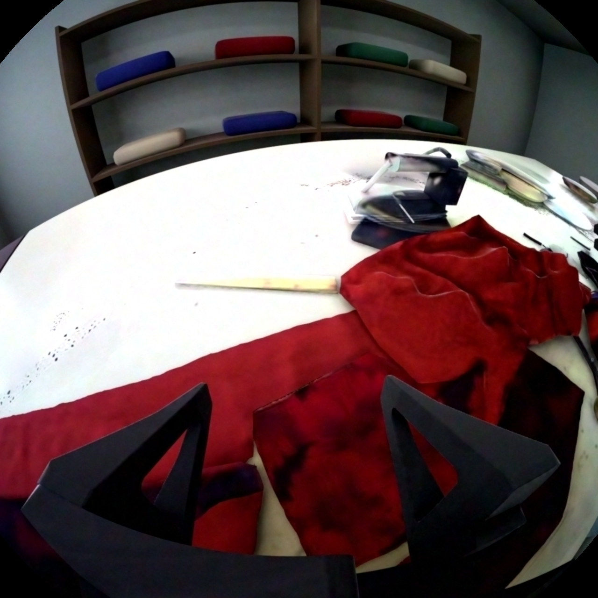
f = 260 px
The surface at (x=315, y=355), left or right of the fingertips, and how much?
=> Right by 0.024 m.
The pale yellow ruler, left or right of the fingertips, and how much?
=> Left by 0.044 m.
The surface at (x=367, y=419), left or right of the fingertips, and how much?
=> Right by 0.077 m.
The surface at (x=343, y=306), left or right of the fingertips, and how much?
=> Right by 0.068 m.
I need the approach-axis distance from the fingertips to the pale yellow ruler.
=> Roughly 0.296 m.
Along the gripper's forward direction, how far do the fingertips have left to the surface at (x=315, y=355)?
=> Roughly 0.173 m.
How far does the arm still need to advance before the fingertips are even with the surface at (x=343, y=306)?
=> Roughly 0.248 m.
